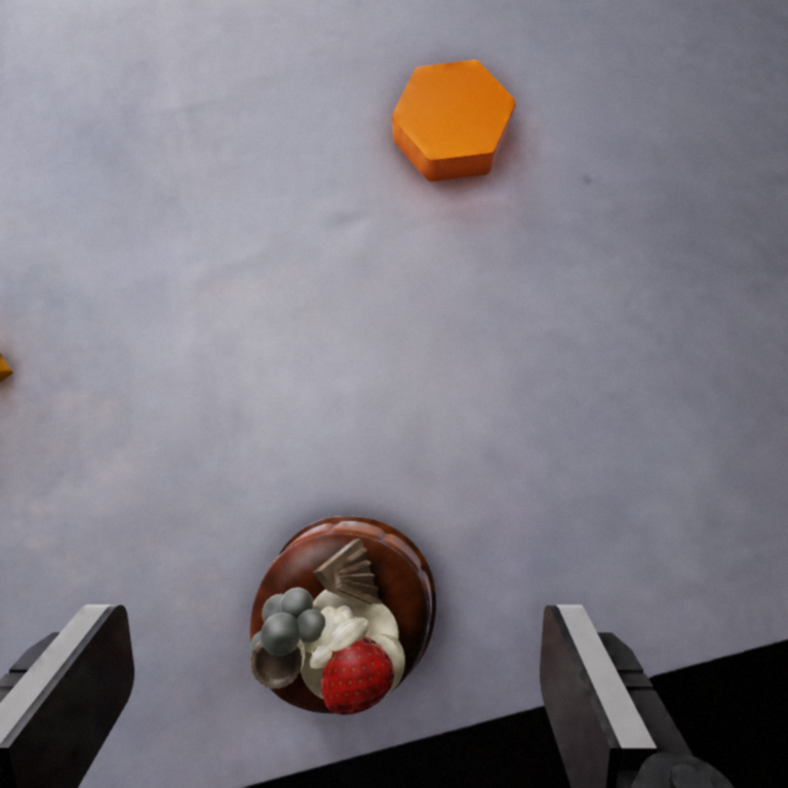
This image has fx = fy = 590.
What tool-frame translation puts the tip on the chocolate cake seen at x=332, y=635?
Answer:
Left by 4 mm, down by 20 mm, forward by 23 mm.
In this picture, how far from the camera is the spot at x=321, y=136?
(A) 182 mm
(B) 265 mm
Answer:
B
How distant is the orange hexagon seen at x=445, y=123 from the gripper fingertips?
(A) 203 mm
(B) 118 mm
Answer:
A
What is the projected distance from the fingertips to the spot at x=69, y=324 along the approach direction?
(A) 137 mm
(B) 211 mm
Answer:
A
